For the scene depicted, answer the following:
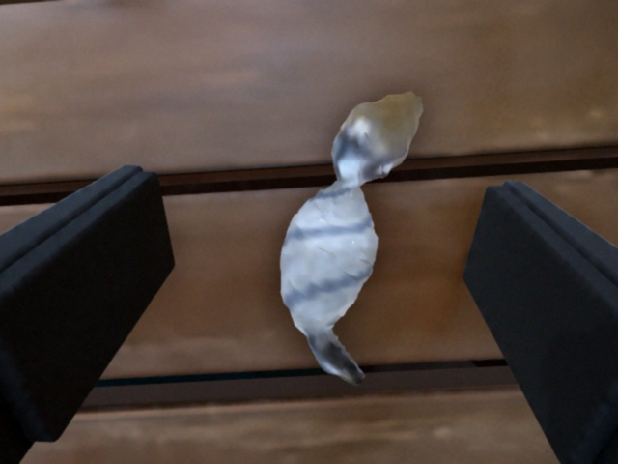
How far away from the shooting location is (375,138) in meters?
0.09

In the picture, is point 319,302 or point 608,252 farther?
point 319,302

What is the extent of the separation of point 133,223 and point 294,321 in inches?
1.95

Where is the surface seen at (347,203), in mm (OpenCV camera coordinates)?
(10, -7, 90)

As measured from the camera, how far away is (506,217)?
0.202 ft

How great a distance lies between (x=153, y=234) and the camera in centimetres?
7.1

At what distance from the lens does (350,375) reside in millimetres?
97

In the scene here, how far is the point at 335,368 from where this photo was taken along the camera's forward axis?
0.10 m

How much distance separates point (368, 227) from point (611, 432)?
61 millimetres

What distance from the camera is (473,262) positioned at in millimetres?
74

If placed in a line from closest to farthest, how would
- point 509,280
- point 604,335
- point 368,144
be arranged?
point 604,335 < point 509,280 < point 368,144

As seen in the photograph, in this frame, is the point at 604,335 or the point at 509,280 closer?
the point at 604,335

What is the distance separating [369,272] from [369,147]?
32 millimetres

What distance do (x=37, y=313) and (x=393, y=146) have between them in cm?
7.4

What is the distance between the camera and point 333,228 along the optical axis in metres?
0.09

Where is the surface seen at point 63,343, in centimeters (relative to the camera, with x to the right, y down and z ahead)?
(-3.2, 1.4, 4.8)

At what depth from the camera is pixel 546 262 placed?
0.05 metres
